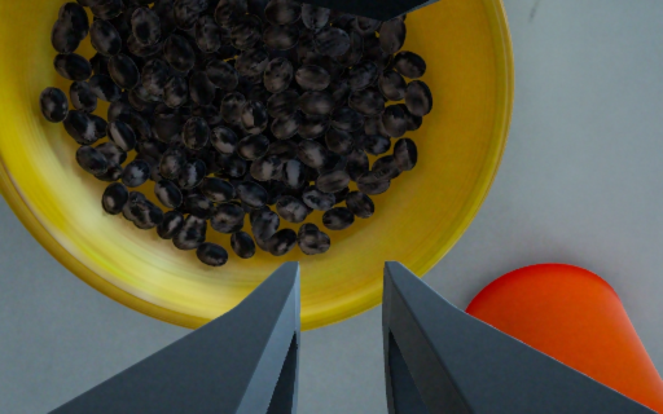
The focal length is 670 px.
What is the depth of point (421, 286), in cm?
11.0
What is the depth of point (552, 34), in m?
0.227
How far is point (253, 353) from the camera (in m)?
0.079
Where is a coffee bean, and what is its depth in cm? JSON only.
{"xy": [112, 95], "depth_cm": 20.5}
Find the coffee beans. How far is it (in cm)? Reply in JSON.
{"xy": [281, 88], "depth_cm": 20.3}
